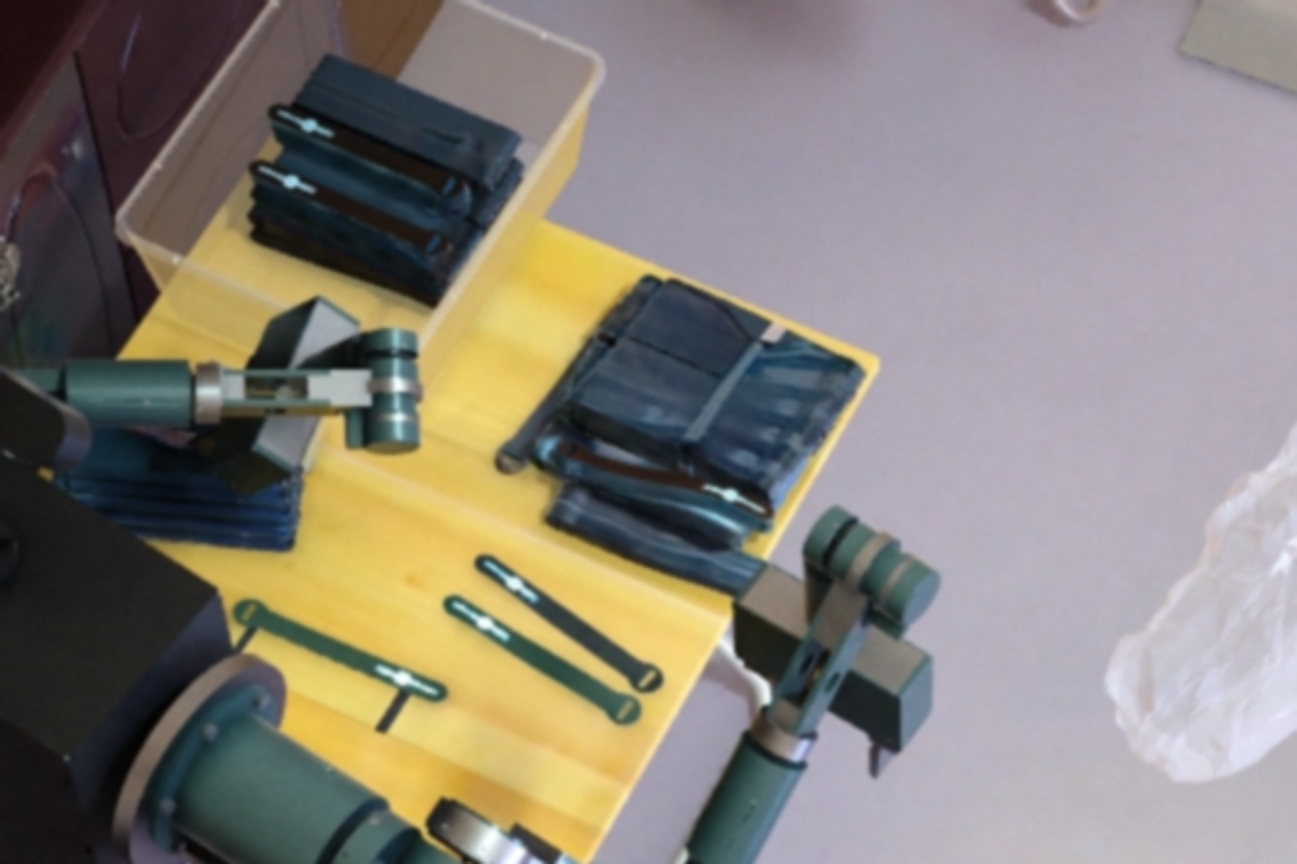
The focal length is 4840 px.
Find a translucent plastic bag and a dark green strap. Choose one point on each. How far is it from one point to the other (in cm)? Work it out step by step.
Translucent plastic bag: pixel (1207, 686), depth: about 454.9 cm
Dark green strap: pixel (475, 620), depth: about 409.0 cm
Gap in the image plane: about 66.2 cm
Depth gap = 454.9 - 409.0 = 45.9 cm
Straight-line distance = sqrt(gap in the image plane^2 + depth gap^2) = sqrt(66.2^2 + 45.9^2) = 80.6 cm
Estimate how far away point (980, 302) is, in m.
4.863
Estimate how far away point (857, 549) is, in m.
3.427
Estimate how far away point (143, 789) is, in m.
3.212
